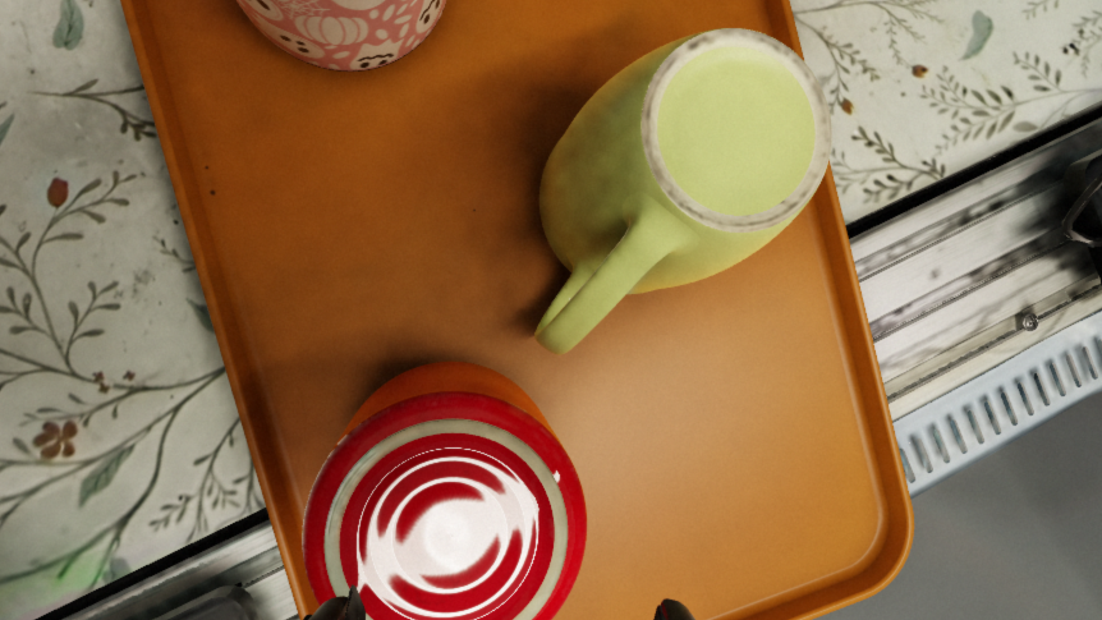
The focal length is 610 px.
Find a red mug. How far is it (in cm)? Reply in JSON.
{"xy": [390, 506], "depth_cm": 17.4}
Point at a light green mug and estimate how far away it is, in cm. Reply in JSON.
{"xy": [685, 123], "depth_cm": 16.9}
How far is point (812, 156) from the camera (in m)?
0.17
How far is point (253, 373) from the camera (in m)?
0.25
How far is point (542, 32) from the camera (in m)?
0.27
